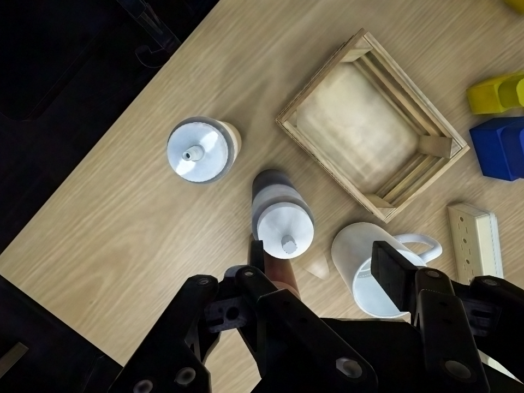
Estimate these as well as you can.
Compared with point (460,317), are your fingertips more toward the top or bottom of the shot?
top

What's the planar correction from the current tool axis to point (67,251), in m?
left: 0.290; down: 0.087

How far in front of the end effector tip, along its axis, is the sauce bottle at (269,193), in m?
0.058

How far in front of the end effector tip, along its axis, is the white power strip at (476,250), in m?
0.143

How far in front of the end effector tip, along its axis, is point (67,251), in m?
0.175

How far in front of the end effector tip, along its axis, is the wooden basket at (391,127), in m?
0.179

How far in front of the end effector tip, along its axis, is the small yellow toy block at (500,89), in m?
0.144

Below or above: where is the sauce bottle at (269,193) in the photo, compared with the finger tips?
above

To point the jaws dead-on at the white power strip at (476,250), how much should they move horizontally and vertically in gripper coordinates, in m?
right: 0.218; down: 0.063

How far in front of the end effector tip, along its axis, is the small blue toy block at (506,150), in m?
0.145

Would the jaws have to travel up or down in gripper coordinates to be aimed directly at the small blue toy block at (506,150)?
up

